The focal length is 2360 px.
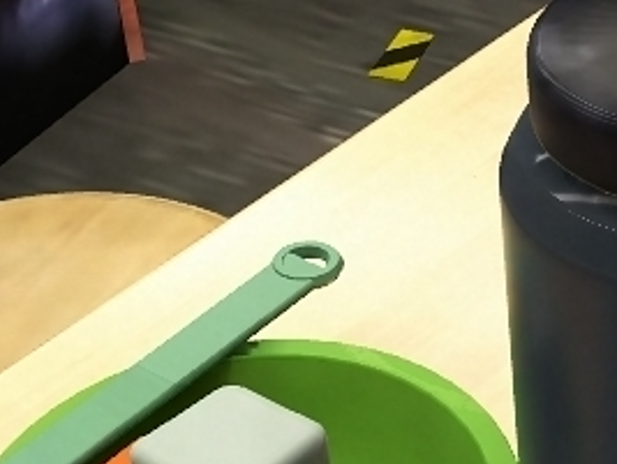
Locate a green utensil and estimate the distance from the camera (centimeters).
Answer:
[216, 335], 63.8 centimeters

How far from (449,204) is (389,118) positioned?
6.0 cm

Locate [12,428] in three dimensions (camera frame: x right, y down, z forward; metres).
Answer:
(-0.091, 0.061, 0.724)

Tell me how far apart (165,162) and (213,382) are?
2.042m

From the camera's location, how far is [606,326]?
45.7 centimetres

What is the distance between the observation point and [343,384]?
2.079 ft

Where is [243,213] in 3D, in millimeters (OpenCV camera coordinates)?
(-22, -6, 806)

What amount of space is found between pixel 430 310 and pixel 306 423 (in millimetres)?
216

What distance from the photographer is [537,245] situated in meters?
0.462

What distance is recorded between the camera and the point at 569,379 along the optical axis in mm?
473

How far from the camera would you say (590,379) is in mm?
468

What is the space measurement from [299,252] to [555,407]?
195mm

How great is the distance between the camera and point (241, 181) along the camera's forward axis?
2627 millimetres

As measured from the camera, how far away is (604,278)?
0.450 metres

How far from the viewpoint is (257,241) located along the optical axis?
791 millimetres

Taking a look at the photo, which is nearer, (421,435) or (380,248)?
(421,435)
